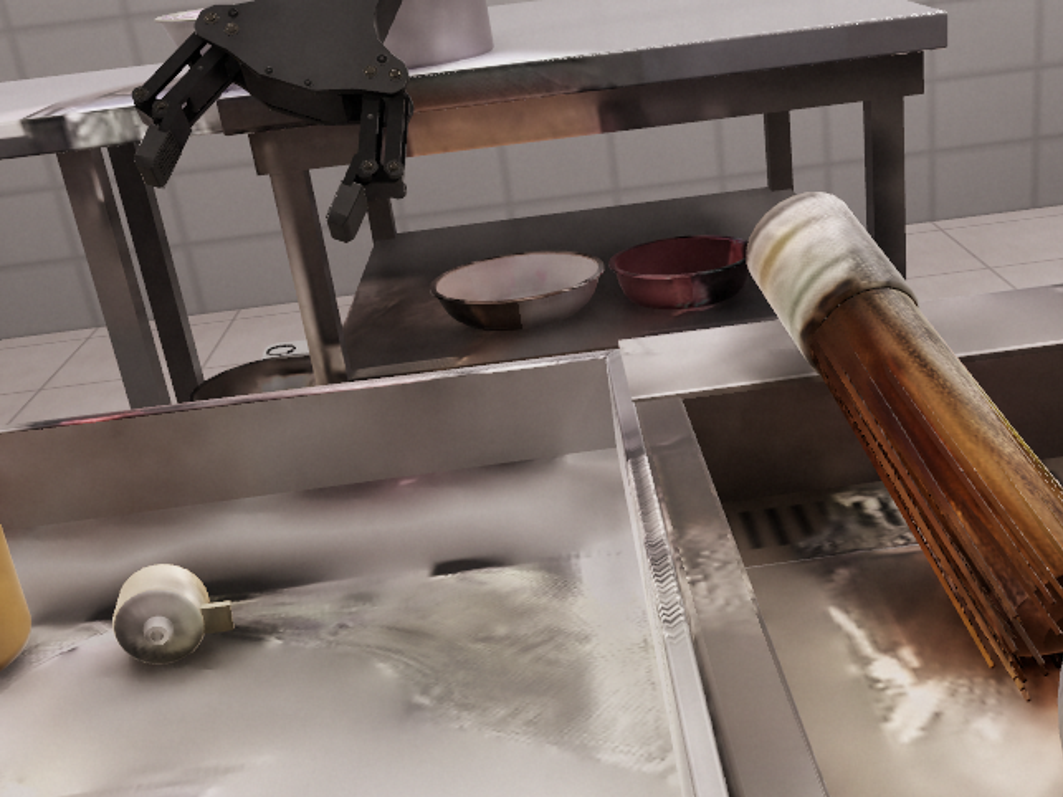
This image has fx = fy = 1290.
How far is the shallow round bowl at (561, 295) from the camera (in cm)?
167.9
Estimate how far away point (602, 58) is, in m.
1.402
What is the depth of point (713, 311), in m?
1.654
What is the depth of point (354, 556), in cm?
61.6
